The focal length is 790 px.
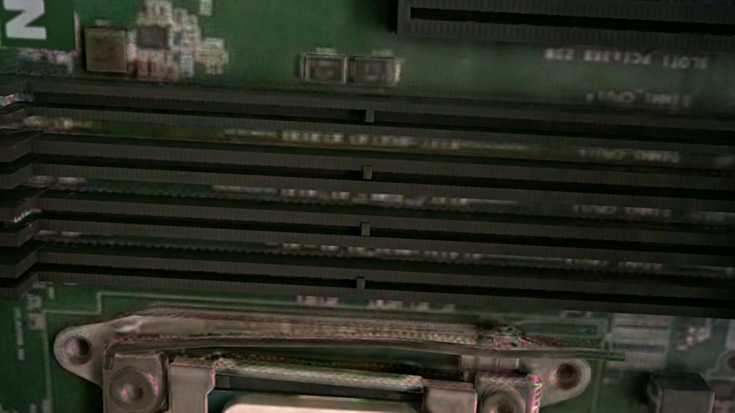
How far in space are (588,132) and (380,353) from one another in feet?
0.187

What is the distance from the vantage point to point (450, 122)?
0.444 ft

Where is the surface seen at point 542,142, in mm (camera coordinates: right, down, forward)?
(30, -11, 133)

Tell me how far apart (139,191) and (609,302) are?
0.088 meters

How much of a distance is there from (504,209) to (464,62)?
2.8 cm

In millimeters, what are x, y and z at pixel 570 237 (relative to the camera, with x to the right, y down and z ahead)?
(36, 5, 139)

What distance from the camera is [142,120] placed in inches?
5.24

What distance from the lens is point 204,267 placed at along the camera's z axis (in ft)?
0.465

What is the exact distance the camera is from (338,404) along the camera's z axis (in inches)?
5.88

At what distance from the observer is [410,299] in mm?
143

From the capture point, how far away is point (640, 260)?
5.51 inches

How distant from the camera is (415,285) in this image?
145 millimetres

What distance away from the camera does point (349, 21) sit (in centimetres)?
13.5

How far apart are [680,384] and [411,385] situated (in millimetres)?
51

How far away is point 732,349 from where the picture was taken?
0.496 feet

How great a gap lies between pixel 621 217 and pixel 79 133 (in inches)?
3.90

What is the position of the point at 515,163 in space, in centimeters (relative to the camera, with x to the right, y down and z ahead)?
(2.6, -0.8, 13.7)

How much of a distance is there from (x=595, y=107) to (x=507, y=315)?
4.2 cm
